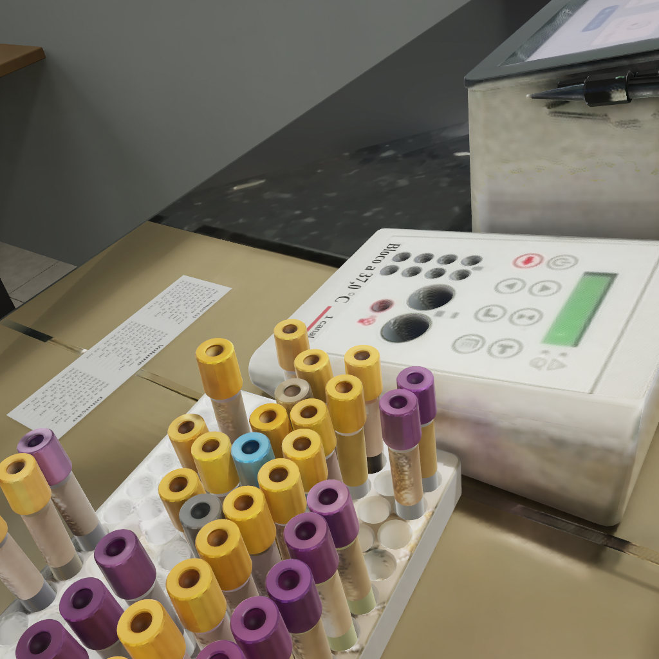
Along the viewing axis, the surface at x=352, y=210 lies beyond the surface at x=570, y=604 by 286 millimeters.
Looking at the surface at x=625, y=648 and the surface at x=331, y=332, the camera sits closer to the surface at x=625, y=648.
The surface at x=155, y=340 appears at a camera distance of 479 millimeters.
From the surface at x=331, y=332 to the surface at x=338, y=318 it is 13 millimeters.
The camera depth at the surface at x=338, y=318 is 395 millimeters.
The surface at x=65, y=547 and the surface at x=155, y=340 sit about 194 millimeters from each other.
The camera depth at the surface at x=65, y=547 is 305 millimeters.
